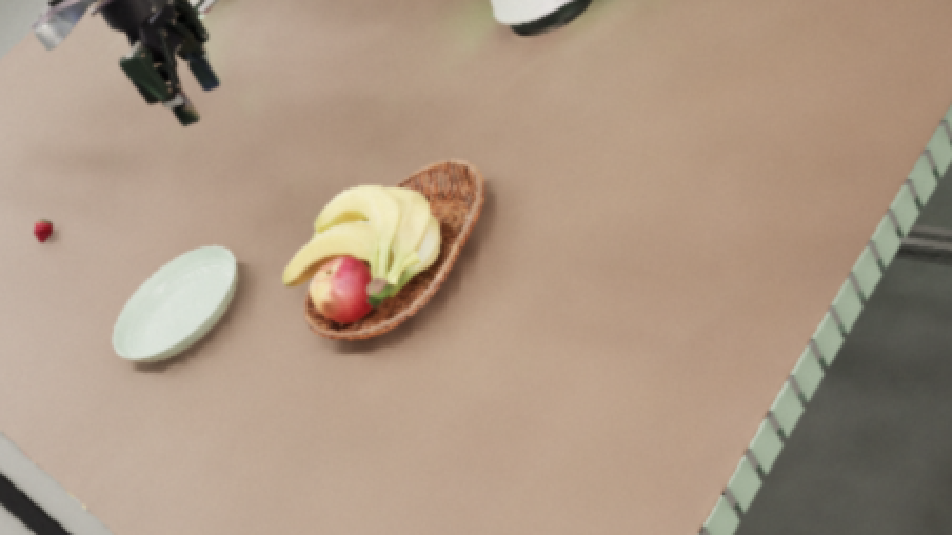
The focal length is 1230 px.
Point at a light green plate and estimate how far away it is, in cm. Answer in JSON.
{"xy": [150, 325], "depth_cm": 168.1}
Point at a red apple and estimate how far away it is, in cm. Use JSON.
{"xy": [333, 291], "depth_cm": 138.5}
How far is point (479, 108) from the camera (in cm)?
165.4
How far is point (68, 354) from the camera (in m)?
1.755
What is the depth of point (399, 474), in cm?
122.1
